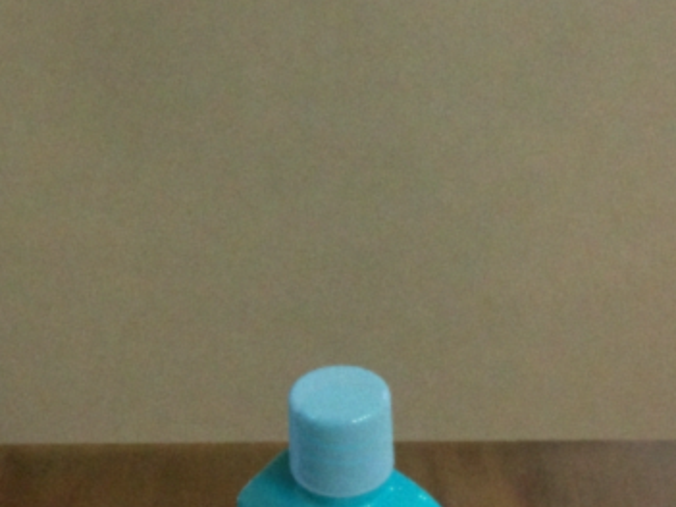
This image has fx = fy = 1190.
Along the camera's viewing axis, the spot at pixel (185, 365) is 626 mm out.
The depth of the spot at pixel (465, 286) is 597 mm.
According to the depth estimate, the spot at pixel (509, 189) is 571 mm from the camera.
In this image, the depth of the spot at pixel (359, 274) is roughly 596 mm.
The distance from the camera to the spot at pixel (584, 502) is 597 mm.
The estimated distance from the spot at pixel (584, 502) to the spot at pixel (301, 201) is 204 mm.
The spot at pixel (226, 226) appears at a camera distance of 586 mm.
